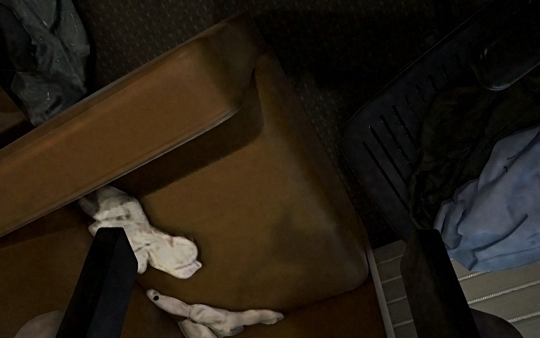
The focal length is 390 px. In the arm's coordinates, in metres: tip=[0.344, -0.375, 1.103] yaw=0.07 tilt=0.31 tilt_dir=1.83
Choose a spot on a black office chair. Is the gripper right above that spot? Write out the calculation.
Black office chair: pixel (500, 44)
Going straight down, the gripper lands at: (293, 4)
Error right in the picture ≈ 0.199 m
Error up in the picture ≈ 0.013 m, after correcting for the viewing angle (in raw pixels, the point is below the landing spot)
Picture right, in the arm's axes = (cos(yaw), sin(yaw)) = (cos(0.07), sin(0.07)) = (0.998, 0.070)
Picture up, in the arm's axes = (-sin(yaw), cos(yaw)) = (-0.070, 0.998)
Move = error right × picture right + error up × picture up = 0.199 × (0.998, 0.070) + 0.013 × (-0.070, 0.998) = (0.198, 0.027) m
Target = tip + move = (0.344, -0.375) + (0.198, 0.027) = (0.542, -0.348) m
Distance to move = √(0.198² + 0.027²) = 0.200 m
Lined up (within 0.02 m)? 0.200 ≥ 0.02, so no
